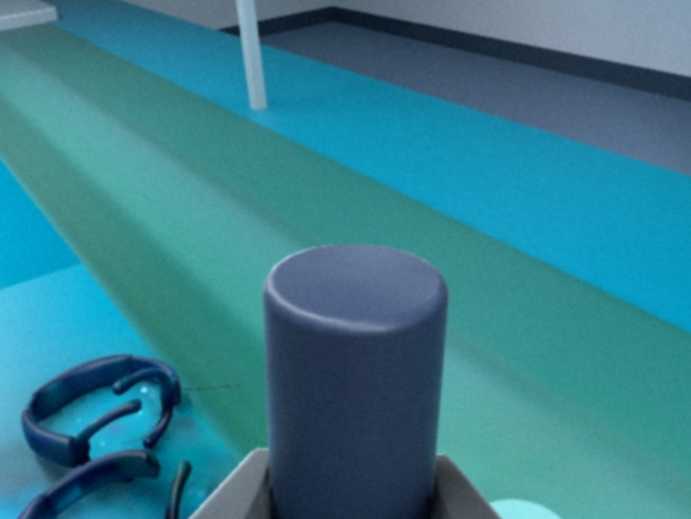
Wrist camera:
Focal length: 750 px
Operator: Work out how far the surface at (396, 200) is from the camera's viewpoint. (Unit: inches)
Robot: approximately 48.2 in
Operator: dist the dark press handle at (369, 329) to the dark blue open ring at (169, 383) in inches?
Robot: approximately 27.7 in
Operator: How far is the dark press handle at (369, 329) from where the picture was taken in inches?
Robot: approximately 3.1 in
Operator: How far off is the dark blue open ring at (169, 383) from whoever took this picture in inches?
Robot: approximately 29.5 in
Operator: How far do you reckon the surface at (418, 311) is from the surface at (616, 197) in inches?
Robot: approximately 45.9 in
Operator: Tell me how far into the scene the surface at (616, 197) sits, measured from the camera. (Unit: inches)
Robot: approximately 45.9 in
